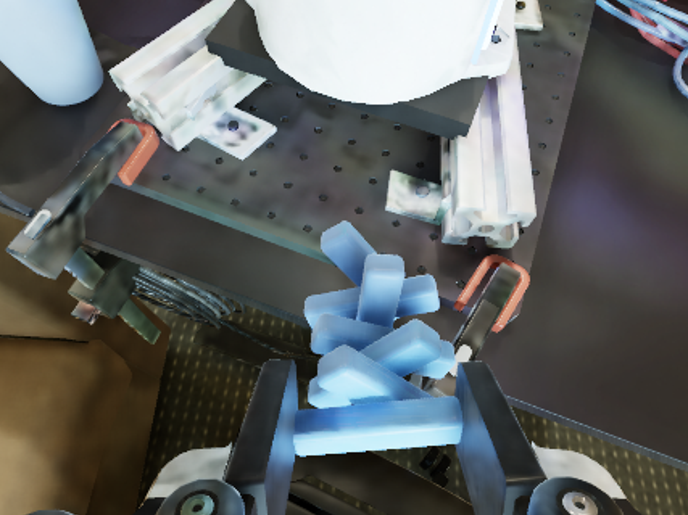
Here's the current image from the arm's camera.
* **Euclidean distance the light blue bars at (374, 372) to the spot at (253, 98) (cm):** 28.4
* **the light blue bars at (374, 372) camera range (cm):** 10.4
* **camera range to the cable hank at (674, 13) (cm):** 36.3
* **further back: the spot at (253, 98) or the spot at (538, 488):** spot at (253, 98)
